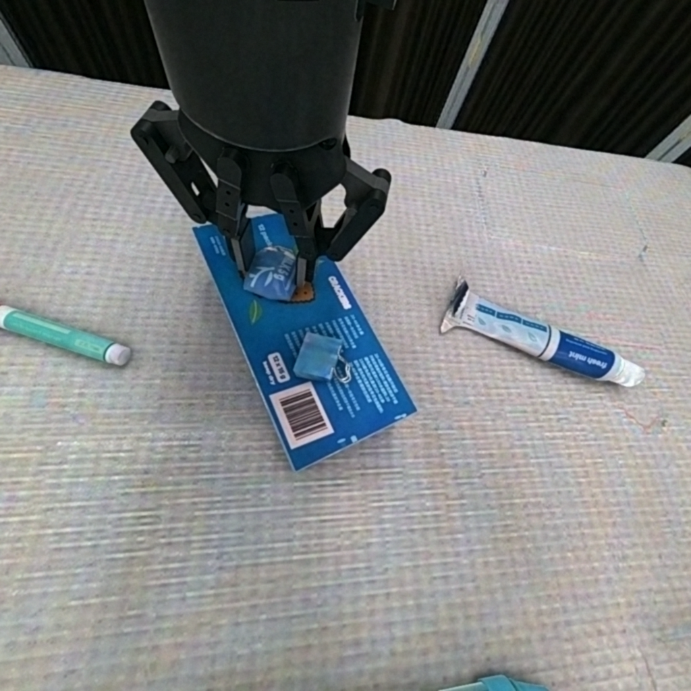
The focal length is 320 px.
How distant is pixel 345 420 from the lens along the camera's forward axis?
0.218m

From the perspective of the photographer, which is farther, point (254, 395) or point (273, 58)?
point (254, 395)

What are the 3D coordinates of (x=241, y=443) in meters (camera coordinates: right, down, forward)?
(-0.083, 0.079, 0.254)

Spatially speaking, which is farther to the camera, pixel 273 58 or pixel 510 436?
pixel 510 436

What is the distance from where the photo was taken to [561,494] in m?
0.280

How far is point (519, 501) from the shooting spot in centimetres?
27.2

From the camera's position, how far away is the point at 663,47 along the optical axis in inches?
26.01

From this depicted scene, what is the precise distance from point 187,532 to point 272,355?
14.0cm

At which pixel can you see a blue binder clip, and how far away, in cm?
(314, 358), 22.2 cm

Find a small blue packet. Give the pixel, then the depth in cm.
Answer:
(262, 277), 24.2 cm

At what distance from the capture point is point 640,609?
25.3cm

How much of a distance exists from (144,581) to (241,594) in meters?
0.065

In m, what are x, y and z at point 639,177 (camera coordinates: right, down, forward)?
(0.472, -0.269, 0.506)

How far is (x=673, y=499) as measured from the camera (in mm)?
296

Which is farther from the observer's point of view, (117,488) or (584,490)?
(584,490)

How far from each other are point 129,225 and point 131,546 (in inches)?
11.30

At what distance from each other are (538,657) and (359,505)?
0.165 metres

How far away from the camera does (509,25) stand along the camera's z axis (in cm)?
79.2

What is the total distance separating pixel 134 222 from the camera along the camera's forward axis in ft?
1.047
